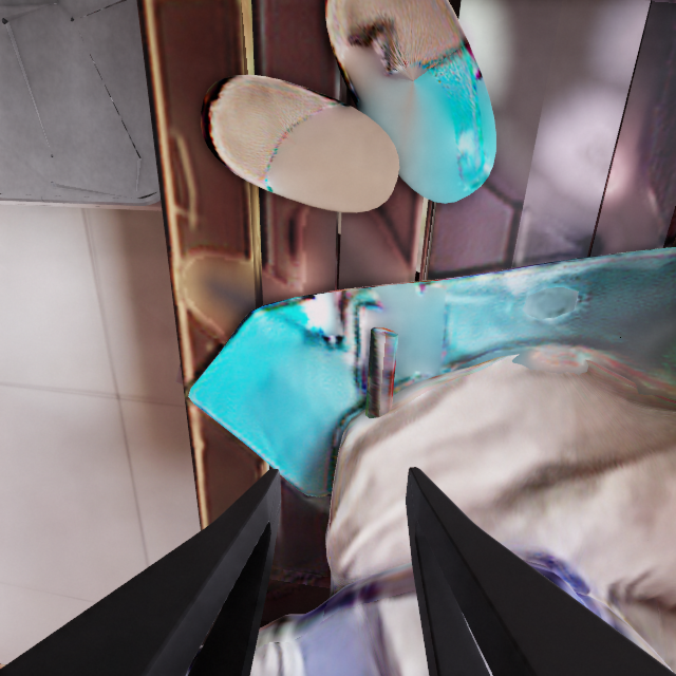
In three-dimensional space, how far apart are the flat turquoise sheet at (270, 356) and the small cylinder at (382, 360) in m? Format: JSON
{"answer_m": 0.078}
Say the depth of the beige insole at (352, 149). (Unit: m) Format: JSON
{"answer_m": 0.201}
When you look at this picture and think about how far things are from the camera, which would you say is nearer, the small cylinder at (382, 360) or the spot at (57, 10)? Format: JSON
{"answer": "small cylinder at (382, 360)"}
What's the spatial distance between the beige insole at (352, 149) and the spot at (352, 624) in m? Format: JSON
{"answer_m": 0.284}
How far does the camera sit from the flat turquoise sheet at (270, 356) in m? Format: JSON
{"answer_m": 0.243}
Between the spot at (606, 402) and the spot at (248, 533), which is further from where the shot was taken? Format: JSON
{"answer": "spot at (606, 402)"}
